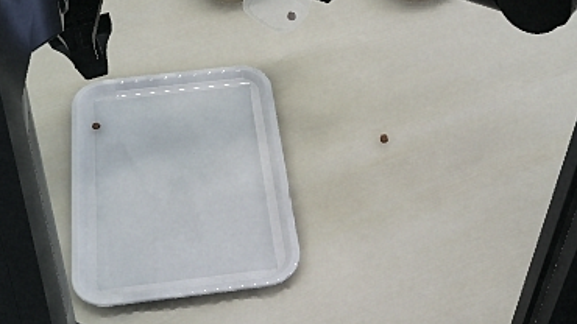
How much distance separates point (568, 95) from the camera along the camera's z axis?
977 mm

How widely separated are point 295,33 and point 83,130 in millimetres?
247

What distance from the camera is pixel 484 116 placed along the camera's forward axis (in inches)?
37.86

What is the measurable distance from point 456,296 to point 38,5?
18.83 inches

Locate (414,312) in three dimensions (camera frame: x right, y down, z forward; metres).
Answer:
(0.105, 0.126, 0.825)

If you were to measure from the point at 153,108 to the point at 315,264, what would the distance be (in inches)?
9.41

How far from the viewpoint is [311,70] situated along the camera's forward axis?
3.293 ft

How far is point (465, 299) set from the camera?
2.728 ft

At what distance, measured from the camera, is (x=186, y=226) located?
87.9 centimetres

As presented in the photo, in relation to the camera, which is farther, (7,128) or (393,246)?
(393,246)

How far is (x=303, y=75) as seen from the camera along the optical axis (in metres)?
1.000

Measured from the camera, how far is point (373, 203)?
89.7 centimetres

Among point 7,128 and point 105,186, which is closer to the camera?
point 7,128

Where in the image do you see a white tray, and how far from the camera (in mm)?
(153,161), 927 mm

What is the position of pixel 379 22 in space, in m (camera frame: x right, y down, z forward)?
(0.097, -0.148, 1.047)

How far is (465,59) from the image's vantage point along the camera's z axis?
3.314 ft

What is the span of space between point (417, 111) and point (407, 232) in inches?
5.76

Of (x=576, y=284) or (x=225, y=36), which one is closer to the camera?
(x=576, y=284)
